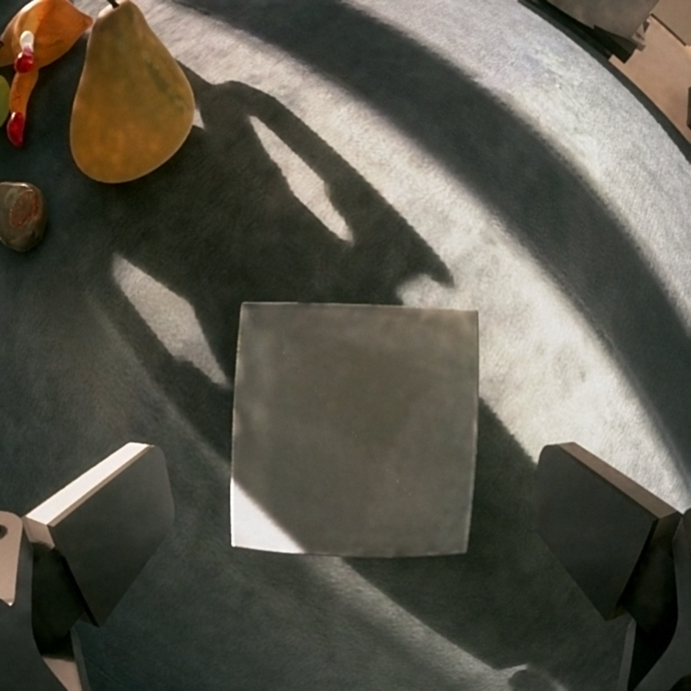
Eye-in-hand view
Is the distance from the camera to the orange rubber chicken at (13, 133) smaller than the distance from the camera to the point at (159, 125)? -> Nope
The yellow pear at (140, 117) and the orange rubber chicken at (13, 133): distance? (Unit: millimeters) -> 175
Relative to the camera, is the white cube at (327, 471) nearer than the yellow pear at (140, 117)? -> Yep
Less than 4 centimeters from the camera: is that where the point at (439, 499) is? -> Nope
